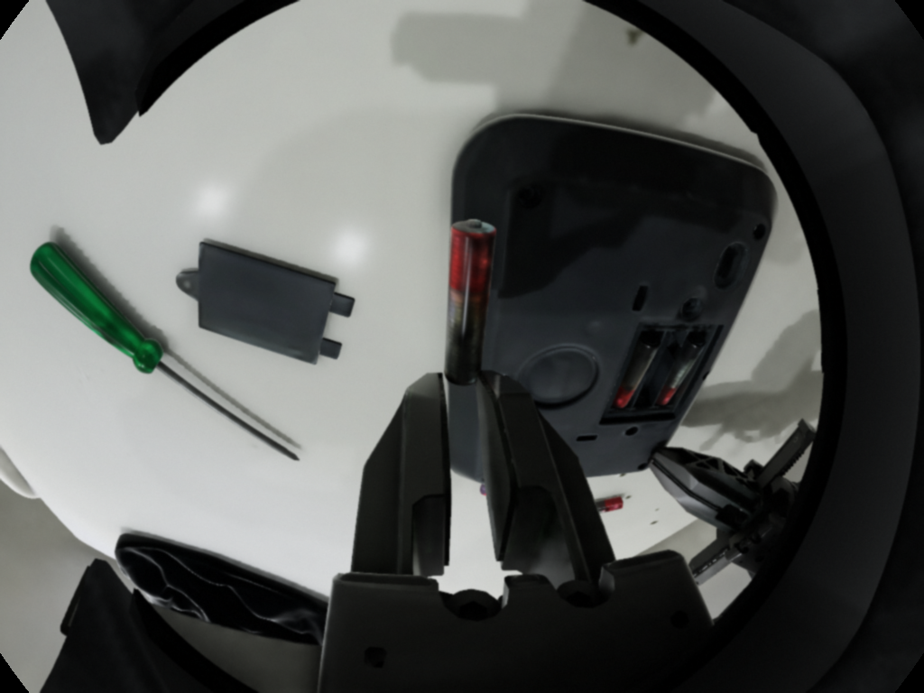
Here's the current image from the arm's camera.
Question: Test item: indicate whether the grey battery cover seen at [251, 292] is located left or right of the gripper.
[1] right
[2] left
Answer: [2] left

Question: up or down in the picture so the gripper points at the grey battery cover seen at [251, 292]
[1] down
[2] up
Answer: [2] up

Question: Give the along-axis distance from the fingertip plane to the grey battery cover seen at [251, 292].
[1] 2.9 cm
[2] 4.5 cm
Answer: [2] 4.5 cm

